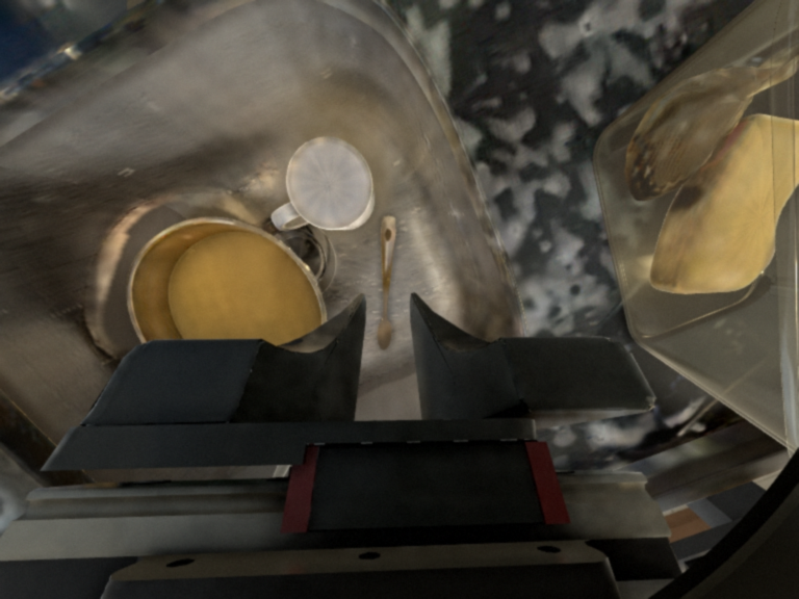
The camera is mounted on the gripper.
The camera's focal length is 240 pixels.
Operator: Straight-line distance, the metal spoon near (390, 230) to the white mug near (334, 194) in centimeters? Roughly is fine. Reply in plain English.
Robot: Roughly 10 centimetres in a straight line.
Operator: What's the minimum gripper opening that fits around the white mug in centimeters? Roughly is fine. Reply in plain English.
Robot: Around 8 centimetres across.
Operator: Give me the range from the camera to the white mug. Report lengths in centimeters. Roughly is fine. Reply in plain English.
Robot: Roughly 23 centimetres from the viewpoint.
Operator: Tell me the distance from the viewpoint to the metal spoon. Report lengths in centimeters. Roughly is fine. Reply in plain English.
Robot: Close to 32 centimetres.
